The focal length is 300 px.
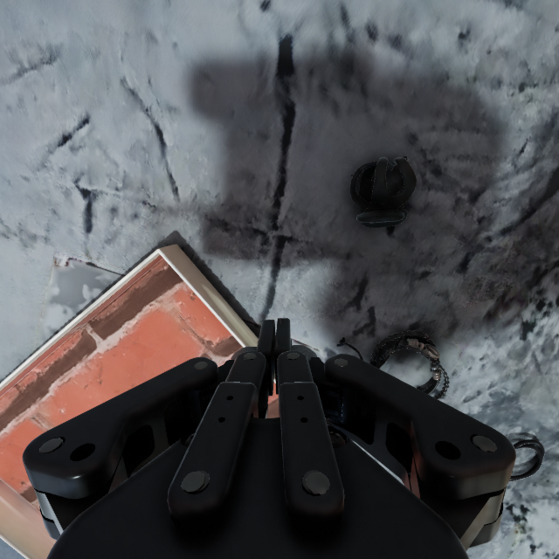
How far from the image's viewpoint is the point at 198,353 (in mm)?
278

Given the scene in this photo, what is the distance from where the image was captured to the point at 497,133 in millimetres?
222

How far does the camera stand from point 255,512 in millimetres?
64

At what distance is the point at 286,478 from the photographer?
0.065 metres

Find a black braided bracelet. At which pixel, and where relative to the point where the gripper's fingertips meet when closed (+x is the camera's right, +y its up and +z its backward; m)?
(438,369), offset (0.143, -0.049, -0.103)

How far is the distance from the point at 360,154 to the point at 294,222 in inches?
2.83

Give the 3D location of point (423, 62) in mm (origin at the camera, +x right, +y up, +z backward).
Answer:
(100, 150, -208)

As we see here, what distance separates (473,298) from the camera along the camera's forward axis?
25.9 centimetres

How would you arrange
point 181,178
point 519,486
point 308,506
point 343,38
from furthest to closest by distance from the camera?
point 519,486
point 181,178
point 343,38
point 308,506

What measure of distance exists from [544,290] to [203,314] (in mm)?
297

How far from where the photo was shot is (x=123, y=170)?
248 millimetres

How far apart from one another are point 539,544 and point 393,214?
15.72 inches

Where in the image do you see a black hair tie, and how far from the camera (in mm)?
(539,461), 294 mm

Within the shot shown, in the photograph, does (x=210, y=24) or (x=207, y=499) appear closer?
(x=207, y=499)

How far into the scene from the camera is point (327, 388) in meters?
0.110

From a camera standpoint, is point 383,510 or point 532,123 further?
point 532,123

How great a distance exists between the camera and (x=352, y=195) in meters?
0.221

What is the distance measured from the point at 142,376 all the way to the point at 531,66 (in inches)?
15.55

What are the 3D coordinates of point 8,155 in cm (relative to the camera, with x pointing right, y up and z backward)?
(-22.4, 10.3, -24.8)
